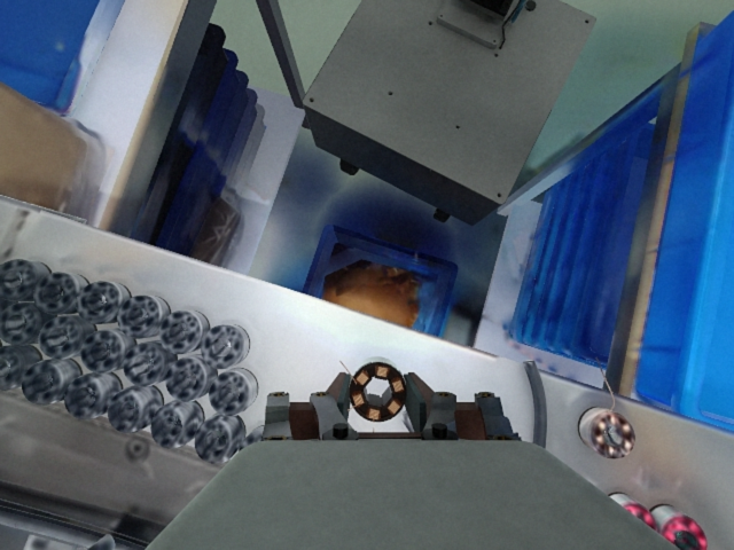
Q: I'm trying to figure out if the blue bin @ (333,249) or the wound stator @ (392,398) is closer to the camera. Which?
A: Closer: the wound stator
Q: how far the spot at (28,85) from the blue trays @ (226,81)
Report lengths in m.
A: Best guess: 0.378 m.
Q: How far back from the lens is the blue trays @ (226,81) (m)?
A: Its depth is about 0.723 m.
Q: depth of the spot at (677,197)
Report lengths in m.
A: 0.397 m from the camera.
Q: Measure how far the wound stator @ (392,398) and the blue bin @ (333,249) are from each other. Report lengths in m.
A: Estimated: 0.939 m.
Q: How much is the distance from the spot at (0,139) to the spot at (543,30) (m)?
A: I'd say 1.059 m.
